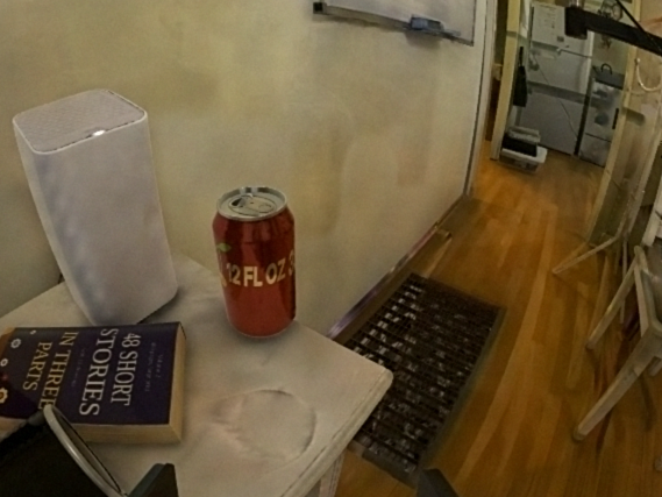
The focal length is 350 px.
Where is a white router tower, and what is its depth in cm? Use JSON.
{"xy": [99, 194], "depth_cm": 23.6}
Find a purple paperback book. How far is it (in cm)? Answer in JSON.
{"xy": [125, 383], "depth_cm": 22.0}
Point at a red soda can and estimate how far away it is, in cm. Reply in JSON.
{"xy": [248, 212], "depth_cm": 25.6}
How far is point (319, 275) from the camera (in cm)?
96.6
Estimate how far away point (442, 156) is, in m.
1.542
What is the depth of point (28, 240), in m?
0.351
